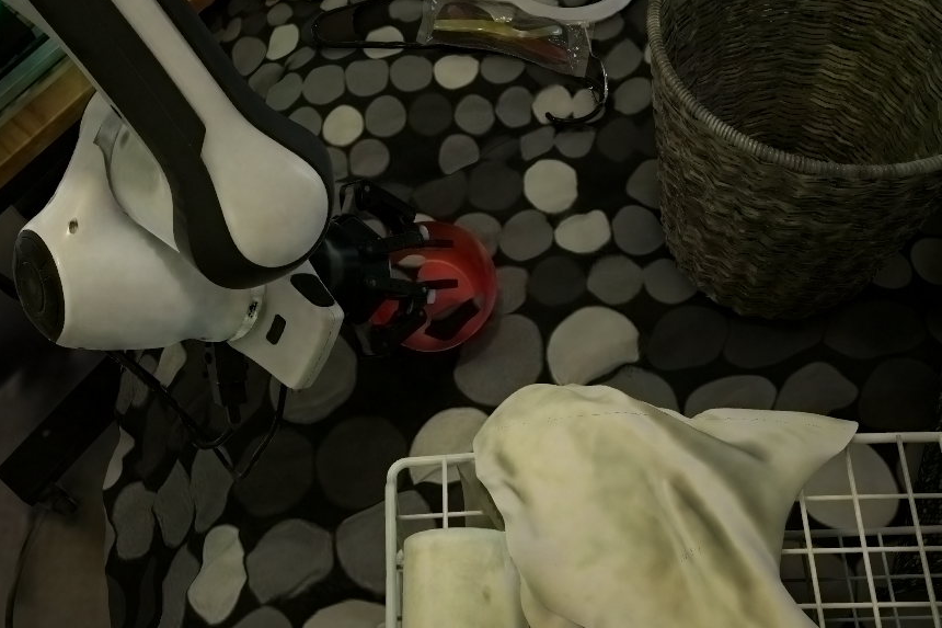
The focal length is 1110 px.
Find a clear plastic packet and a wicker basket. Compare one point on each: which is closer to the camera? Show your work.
Clear plastic packet: at (483, 24), depth ≈ 106.9 cm
Wicker basket: at (731, 198), depth ≈ 83.5 cm
Comparison: 83.5 < 106.9
Answer: wicker basket
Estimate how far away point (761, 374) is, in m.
0.963
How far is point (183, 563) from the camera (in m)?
1.021
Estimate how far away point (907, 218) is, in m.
0.824
